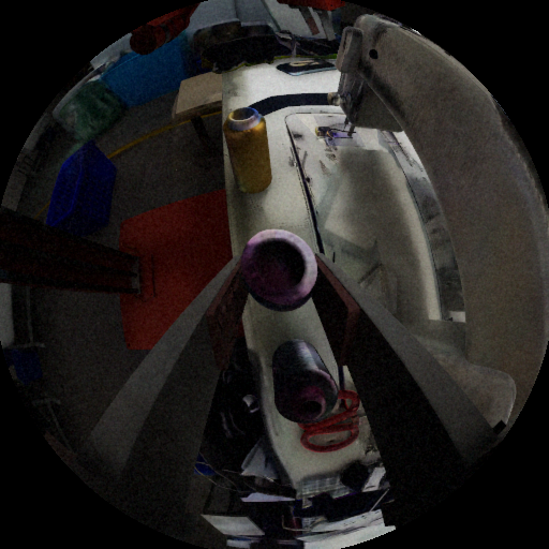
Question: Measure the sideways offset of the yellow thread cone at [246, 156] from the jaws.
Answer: Lining my fingers up with the yellow thread cone at [246, 156] takes a sideways move of 3.0 centimetres left.

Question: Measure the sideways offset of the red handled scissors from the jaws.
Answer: Lining my fingers up with the red handled scissors takes a sideways move of 7.8 centimetres right.

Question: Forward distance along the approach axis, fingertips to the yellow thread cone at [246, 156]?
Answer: The approach-axis offset between the TCP and the yellow thread cone at [246, 156] is 9.9 centimetres.

